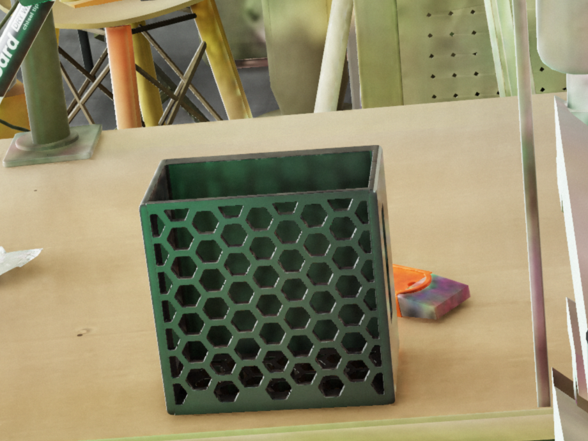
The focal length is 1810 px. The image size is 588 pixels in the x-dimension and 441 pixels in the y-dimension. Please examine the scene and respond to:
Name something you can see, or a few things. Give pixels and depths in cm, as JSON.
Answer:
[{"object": "long orange bar", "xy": [417, 287], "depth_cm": 116.9}]

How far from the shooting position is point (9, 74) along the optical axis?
104.5 centimetres

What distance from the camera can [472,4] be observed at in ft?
7.022

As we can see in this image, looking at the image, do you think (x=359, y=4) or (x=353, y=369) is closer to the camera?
(x=353, y=369)

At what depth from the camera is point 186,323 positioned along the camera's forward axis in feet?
3.671

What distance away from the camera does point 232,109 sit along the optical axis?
8.478 feet

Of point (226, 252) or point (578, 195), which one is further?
point (226, 252)

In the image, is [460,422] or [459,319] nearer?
[460,422]

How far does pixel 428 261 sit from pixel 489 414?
0.236m

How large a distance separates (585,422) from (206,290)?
0.419 m

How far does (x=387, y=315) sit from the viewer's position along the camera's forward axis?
1.033m

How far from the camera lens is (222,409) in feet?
3.489

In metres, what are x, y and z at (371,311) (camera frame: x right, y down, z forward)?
(0.044, 0.052, 1.033)

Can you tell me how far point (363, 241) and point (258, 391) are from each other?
11.2 centimetres

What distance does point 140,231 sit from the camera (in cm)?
136.7

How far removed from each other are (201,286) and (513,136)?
1.701ft

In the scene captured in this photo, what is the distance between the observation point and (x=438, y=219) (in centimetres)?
132.7

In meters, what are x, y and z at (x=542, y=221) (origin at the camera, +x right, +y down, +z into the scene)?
(0.179, 0.001, 1.303)
